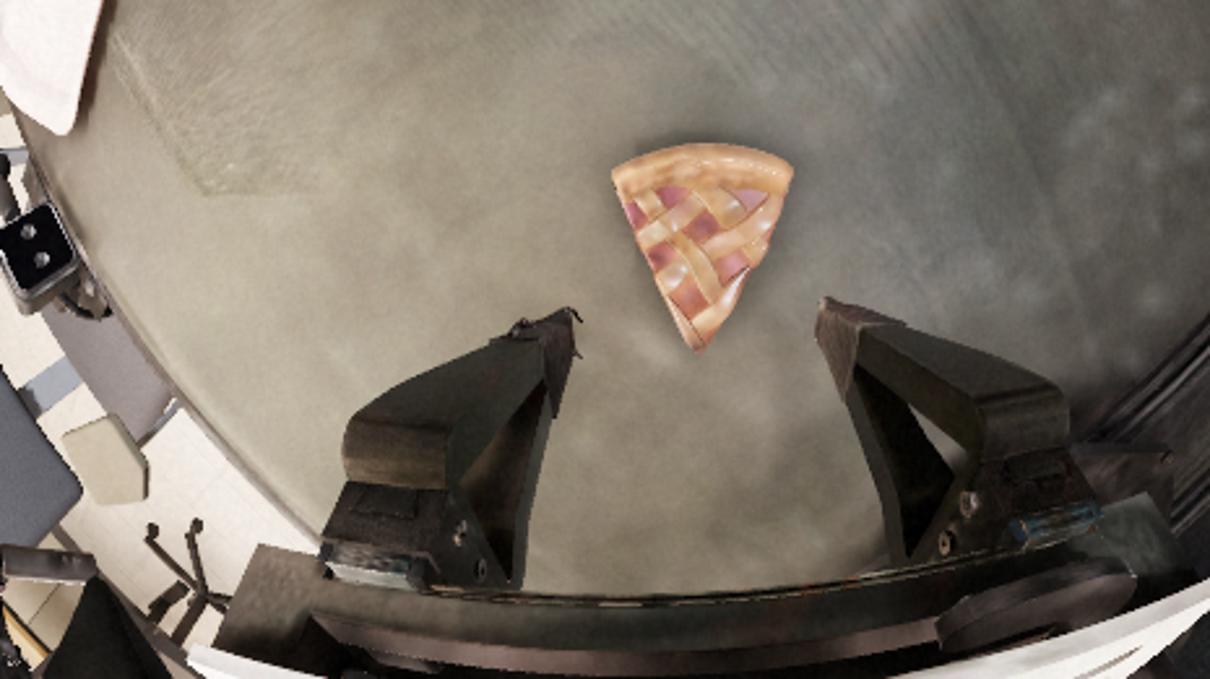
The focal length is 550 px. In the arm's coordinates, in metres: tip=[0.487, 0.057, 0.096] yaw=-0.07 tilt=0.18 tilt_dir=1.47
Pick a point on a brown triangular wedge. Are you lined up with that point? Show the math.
Brown triangular wedge: at (690, 225)
Going straight down, the gripper lands at: (691, 281)
Gap right in the image ≈ 0.000 m
Gap up in the image ≈ 0.019 m
Image right, in the arm's axes = (cos(yaw), sin(yaw)) = (cos(-0.07), sin(-0.07)) = (0.998, -0.070)
Image up, in the arm's axes = (-sin(yaw), cos(yaw)) = (0.070, 0.998)
Move = gap right × image right + gap up × image up = 0.000 × (0.998, -0.070) + 0.019 × (0.070, 0.998) = (0.001, 0.019) m
Target = tip + move = (0.487, 0.057) + (0.001, 0.019) = (0.488, 0.076) m
Distance to move = √(0.001² + 0.019²) = 0.019 m
Lined up (within 0.02 m)? 0.019 < 0.02, so yes
